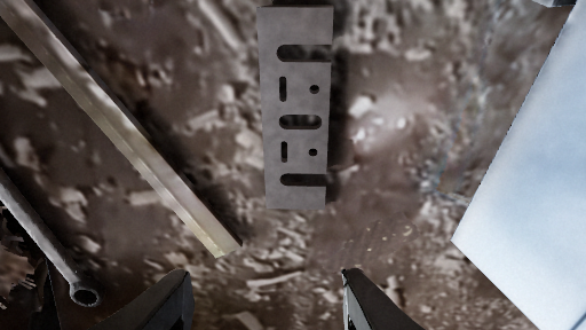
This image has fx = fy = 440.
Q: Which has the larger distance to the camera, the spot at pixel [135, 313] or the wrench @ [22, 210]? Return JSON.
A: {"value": "wrench @ [22, 210]"}
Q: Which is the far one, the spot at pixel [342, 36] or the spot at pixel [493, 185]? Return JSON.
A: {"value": "spot at pixel [342, 36]"}
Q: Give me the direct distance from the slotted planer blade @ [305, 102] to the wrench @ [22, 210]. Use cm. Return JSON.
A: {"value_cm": 13.0}
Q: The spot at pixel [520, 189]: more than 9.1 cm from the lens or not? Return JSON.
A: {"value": true}
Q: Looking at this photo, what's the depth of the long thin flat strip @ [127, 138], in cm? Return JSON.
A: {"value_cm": 16.9}
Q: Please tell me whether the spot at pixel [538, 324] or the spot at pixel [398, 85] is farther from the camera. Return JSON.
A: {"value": "spot at pixel [398, 85]"}
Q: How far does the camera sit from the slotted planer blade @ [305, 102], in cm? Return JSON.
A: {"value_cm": 15.9}
